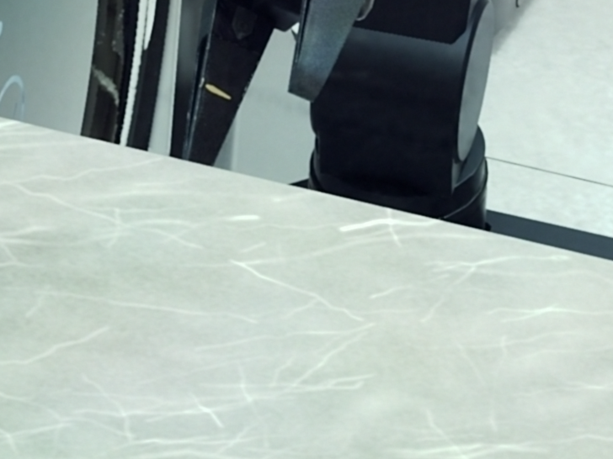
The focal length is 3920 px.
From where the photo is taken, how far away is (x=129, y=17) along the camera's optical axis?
1.871 metres

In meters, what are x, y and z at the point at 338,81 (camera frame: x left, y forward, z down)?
(-0.014, 1.675, -0.063)

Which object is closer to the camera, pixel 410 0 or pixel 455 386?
pixel 455 386

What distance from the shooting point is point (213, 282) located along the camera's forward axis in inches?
43.54

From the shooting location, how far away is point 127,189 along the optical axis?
1143 mm

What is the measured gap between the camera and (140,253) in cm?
111.5

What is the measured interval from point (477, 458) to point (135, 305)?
112 mm

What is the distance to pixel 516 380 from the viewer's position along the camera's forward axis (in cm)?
107.8

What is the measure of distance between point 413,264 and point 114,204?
3.50 inches

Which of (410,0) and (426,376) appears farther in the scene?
(410,0)

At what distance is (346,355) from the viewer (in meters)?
1.081

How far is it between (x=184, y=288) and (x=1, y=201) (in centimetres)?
6.6

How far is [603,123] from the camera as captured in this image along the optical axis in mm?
2873

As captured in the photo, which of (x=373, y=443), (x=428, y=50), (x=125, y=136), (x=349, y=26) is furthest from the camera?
(x=125, y=136)

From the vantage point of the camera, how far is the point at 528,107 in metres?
2.883

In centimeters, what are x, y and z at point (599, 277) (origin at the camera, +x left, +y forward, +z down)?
(-8.4, 112.4, 1.4)

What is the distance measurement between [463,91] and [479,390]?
60.4cm

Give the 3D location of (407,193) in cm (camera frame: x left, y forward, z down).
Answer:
(-4.4, 170.7, -1.6)

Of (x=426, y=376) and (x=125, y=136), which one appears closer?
(x=426, y=376)

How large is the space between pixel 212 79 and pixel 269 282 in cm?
37.0

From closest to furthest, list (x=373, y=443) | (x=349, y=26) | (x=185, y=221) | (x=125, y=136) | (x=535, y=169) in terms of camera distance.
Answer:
(x=373, y=443) → (x=185, y=221) → (x=349, y=26) → (x=125, y=136) → (x=535, y=169)

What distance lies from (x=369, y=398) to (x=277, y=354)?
0.031 metres

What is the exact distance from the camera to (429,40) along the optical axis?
5.476 feet
